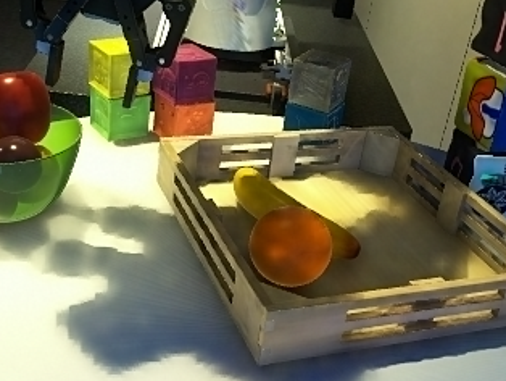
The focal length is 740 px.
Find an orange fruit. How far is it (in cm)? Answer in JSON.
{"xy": [302, 236], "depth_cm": 60.8}
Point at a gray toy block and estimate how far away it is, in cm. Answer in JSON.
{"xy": [311, 75], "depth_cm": 86.5}
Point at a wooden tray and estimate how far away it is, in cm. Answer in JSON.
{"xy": [408, 236], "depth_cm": 74.3}
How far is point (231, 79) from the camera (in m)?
1.17
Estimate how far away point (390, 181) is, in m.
0.85
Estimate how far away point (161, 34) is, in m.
1.26
